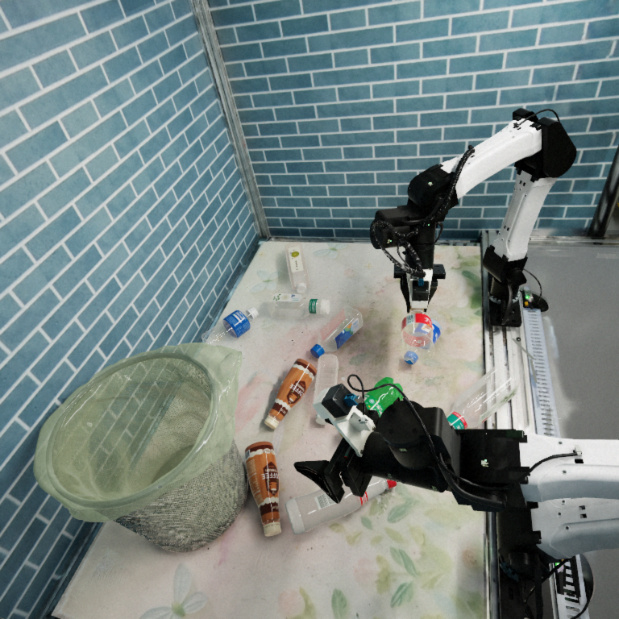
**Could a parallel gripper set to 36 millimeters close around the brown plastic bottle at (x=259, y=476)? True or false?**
false

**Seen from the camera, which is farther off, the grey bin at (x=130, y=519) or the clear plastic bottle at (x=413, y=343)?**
The clear plastic bottle is deeper.

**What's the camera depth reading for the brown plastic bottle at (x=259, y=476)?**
That's 789 millimeters.

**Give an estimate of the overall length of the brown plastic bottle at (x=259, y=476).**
around 143 millimeters

